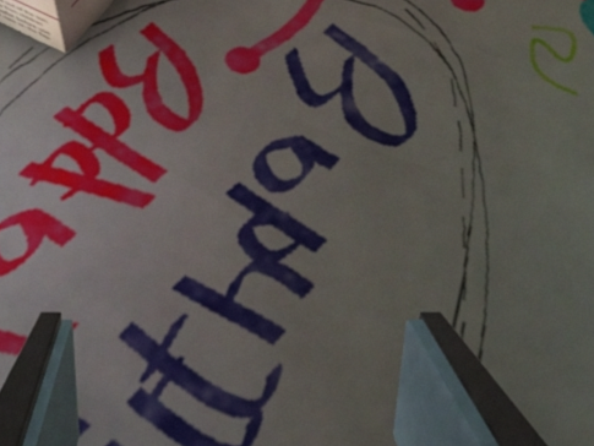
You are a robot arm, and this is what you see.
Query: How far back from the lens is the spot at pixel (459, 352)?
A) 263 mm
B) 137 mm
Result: B
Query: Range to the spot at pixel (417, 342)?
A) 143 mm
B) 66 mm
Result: A
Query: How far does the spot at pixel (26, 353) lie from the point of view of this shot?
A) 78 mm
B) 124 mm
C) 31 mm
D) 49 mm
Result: B
